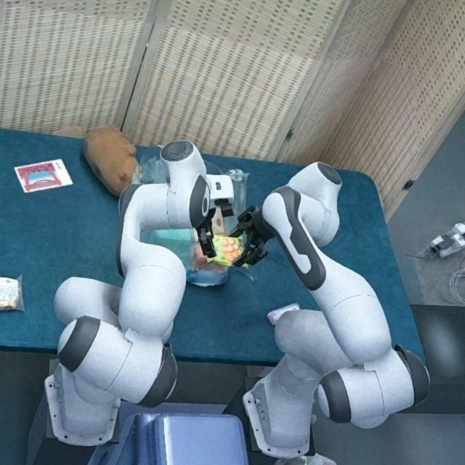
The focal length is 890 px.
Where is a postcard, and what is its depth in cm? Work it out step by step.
Location: (51, 177)
Endpoints: (19, 180), (66, 171)
Span in the image = sqrt((66 - 19)**2 + (180 - 171)**2) = 48 px
Physical span ~ 13.9 cm
Distance from the camera = focal length * physical span / span in the image = 890 * 13.9 / 48 = 257.7 cm
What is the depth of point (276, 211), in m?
1.838
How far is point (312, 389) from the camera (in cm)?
214.3
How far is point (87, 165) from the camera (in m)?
2.573
